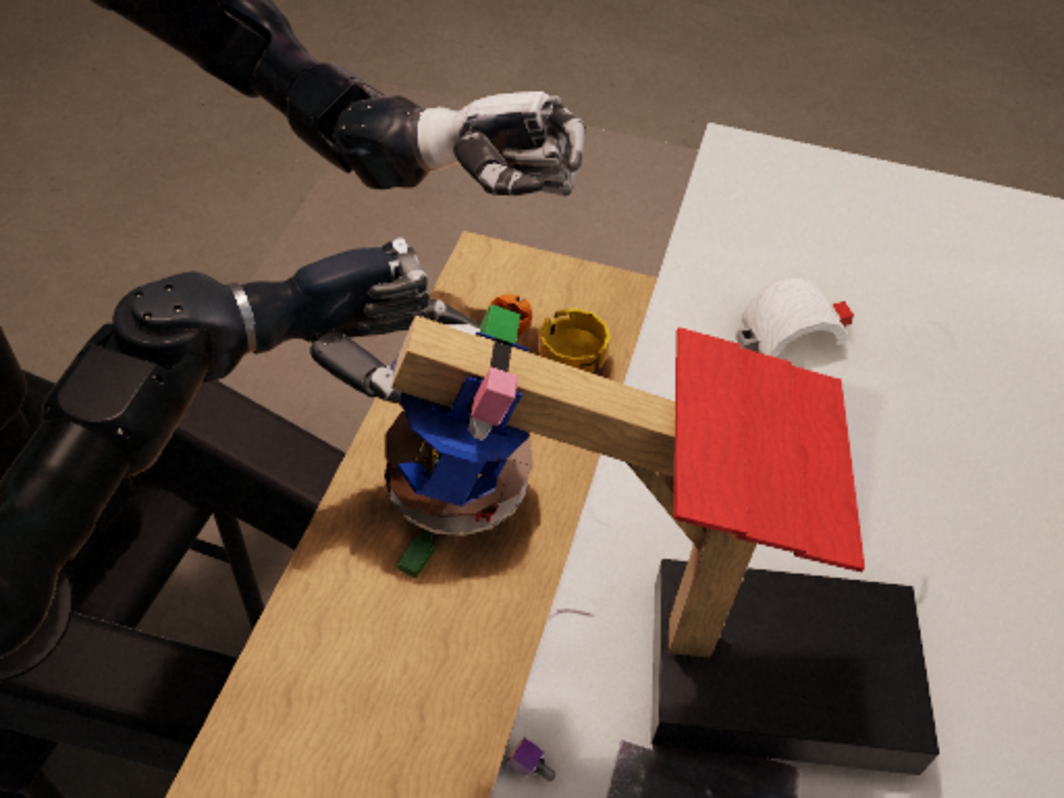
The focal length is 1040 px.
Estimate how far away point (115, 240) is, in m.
2.134
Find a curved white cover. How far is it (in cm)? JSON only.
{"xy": [799, 314], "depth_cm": 95.0}
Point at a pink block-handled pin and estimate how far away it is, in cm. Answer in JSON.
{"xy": [499, 402], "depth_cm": 51.0}
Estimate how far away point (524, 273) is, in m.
1.165
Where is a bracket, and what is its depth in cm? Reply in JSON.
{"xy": [458, 462], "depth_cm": 55.6}
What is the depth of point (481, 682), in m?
0.851
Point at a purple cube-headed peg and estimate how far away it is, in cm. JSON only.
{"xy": [522, 755], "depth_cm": 70.4}
